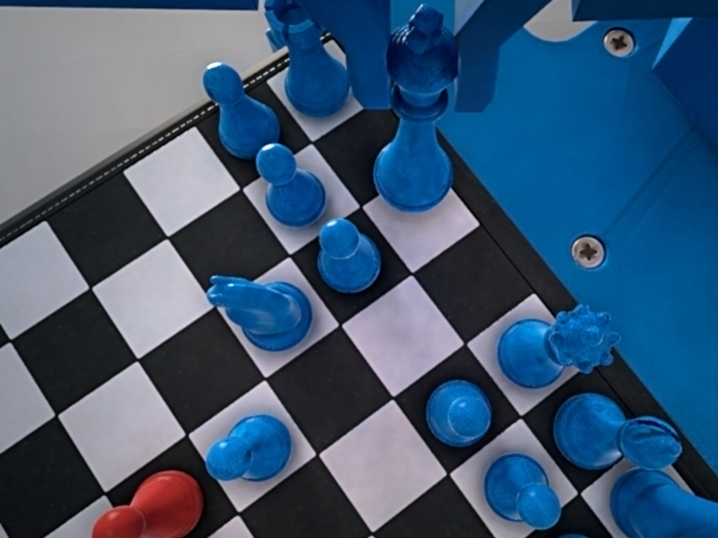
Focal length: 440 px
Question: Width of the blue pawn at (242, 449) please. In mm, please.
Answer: 14mm

